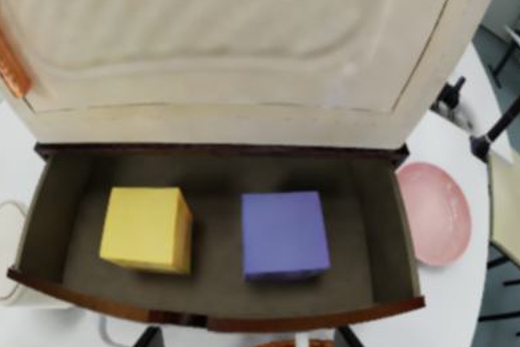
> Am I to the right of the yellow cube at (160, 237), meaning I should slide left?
yes
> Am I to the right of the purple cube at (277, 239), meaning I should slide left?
no
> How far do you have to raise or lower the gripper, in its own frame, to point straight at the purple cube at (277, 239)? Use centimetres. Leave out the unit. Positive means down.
-4.4
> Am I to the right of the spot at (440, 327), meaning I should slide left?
no
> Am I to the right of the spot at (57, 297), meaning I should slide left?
yes
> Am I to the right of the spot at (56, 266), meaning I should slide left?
yes
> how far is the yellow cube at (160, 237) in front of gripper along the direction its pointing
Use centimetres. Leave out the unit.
4.8
